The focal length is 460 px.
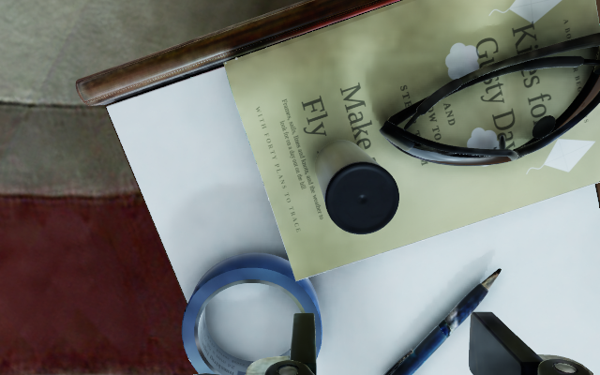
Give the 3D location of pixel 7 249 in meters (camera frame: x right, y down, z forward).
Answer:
(-0.466, 0.099, 0.736)

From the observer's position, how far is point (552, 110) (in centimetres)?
26.7

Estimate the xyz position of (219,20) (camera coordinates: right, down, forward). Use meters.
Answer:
(-0.116, -0.243, 0.671)

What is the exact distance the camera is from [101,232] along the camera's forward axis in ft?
2.40

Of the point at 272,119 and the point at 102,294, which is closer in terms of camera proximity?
the point at 272,119

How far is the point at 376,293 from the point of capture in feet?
1.08

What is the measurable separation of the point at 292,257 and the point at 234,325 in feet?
0.28

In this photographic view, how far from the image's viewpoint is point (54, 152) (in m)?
0.71

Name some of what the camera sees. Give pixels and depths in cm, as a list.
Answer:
- dark cylinder (348, 176): 19.2 cm
- blue pen (474, 298): 31.9 cm

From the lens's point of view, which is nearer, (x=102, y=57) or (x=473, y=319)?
(x=473, y=319)

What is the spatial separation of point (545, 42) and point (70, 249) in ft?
2.36

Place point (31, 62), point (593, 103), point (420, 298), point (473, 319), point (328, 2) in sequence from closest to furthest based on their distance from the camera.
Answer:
point (473, 319)
point (593, 103)
point (328, 2)
point (420, 298)
point (31, 62)

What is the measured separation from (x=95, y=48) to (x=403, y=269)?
0.57 meters

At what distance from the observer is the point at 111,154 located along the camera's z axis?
0.71 metres

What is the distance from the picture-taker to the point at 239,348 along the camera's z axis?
33.6cm

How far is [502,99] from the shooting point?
10.48 inches

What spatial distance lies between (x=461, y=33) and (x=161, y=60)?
0.18 m

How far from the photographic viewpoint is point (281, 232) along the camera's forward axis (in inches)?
11.11
